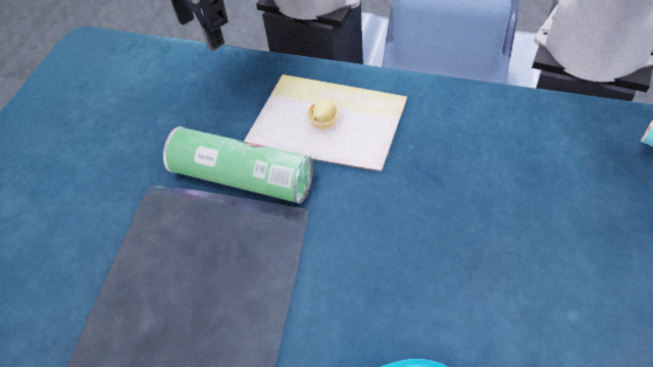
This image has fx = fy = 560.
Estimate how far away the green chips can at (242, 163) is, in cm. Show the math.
Real span ≈ 20.2 cm
Endpoints: (168, 145), (311, 181)
Span in pixels = √((311 - 168)² + (181 - 145)²) = 147 px
Distance = focal length × real span / span in pixels = 560 × 20.2 / 147 = 77.0 cm
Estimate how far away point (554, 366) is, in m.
0.618
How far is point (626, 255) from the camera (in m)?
0.690
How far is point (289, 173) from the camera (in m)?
0.728
